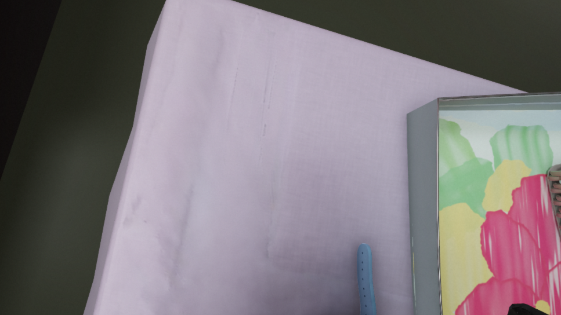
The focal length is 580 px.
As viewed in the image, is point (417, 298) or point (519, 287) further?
point (519, 287)

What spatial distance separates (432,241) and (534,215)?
109mm

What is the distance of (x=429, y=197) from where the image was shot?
1.273 ft

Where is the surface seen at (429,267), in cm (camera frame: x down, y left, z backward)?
(7.3, -9.9, -38.5)

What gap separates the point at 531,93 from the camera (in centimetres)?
40.8

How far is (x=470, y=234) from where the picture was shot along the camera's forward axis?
0.423m

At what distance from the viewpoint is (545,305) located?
43.5 centimetres

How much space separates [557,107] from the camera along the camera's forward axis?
44.6cm

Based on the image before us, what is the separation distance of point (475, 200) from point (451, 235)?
0.033m

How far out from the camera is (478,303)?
16.53 inches

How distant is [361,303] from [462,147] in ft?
0.449

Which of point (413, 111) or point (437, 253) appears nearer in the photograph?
point (437, 253)

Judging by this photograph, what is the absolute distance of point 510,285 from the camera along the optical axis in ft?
1.405

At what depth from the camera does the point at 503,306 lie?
425 millimetres

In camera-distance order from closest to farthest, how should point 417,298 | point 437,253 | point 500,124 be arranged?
point 437,253
point 417,298
point 500,124

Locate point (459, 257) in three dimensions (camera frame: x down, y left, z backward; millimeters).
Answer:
(72, -130, -419)

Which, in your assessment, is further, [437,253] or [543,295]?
[543,295]

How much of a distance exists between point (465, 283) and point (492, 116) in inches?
4.82

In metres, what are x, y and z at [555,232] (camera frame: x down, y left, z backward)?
(0.057, -0.210, -0.443)

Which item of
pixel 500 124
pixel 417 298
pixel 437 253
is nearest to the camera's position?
pixel 437 253

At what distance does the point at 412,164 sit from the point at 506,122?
8.1 cm

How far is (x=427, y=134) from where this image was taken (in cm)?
39.5
